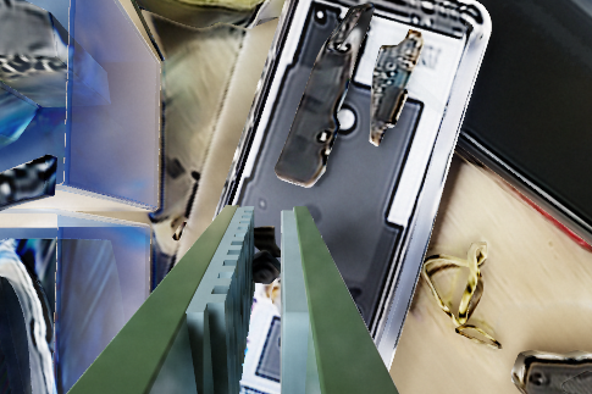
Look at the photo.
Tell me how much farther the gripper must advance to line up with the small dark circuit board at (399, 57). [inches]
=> 2.1 in
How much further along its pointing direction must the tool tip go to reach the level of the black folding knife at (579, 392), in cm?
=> 1.8 cm
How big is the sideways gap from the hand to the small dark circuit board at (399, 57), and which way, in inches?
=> right by 1.9 in
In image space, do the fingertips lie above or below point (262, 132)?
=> below
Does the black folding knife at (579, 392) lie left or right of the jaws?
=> right
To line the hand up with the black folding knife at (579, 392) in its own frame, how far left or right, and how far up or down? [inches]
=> right by 4.8 in, then down by 2.8 in
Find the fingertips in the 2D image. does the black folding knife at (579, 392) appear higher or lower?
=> lower
